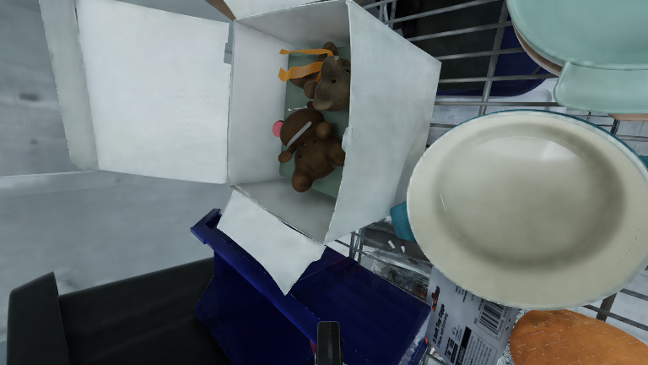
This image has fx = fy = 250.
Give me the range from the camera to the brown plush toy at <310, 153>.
about 7.7 inches
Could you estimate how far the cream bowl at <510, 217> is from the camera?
about 7.9 inches
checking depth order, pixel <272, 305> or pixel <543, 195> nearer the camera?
pixel <543, 195>
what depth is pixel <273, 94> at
about 9.6 inches
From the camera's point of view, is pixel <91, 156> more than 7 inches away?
yes
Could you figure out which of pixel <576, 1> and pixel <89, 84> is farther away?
pixel <89, 84>
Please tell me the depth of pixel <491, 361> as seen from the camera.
about 7.8 inches
